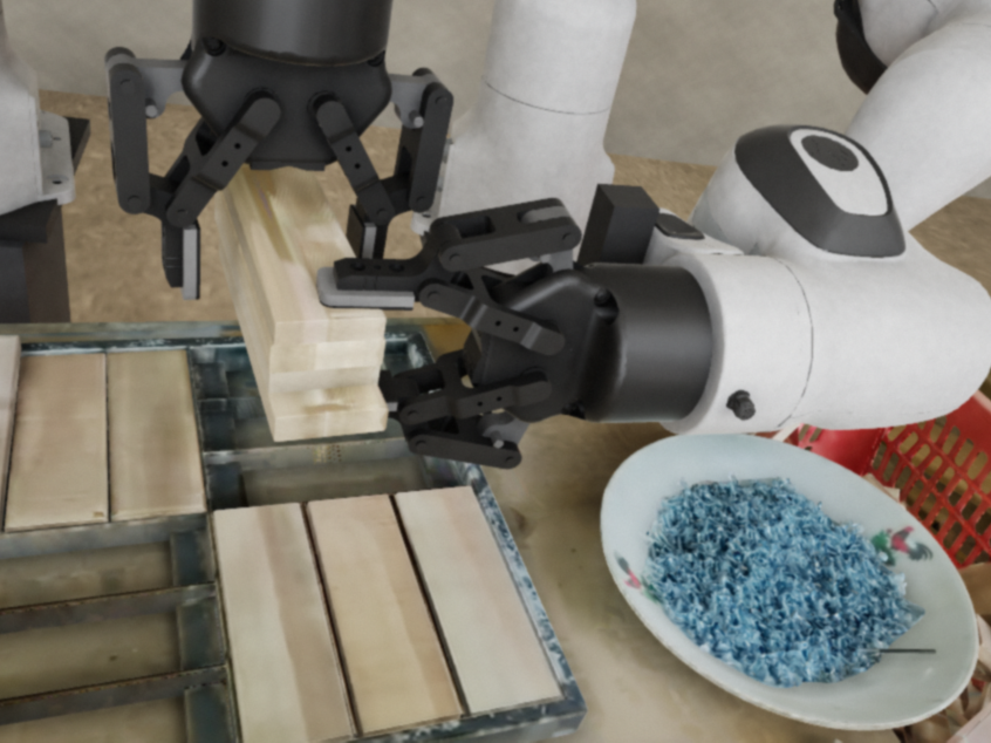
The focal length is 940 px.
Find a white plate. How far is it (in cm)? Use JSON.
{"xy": [913, 695], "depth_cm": 47.8}
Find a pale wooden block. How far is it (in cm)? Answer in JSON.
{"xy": [55, 497], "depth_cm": 48.2}
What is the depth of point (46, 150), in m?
0.78
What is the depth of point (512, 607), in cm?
48.5
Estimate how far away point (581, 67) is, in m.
0.71
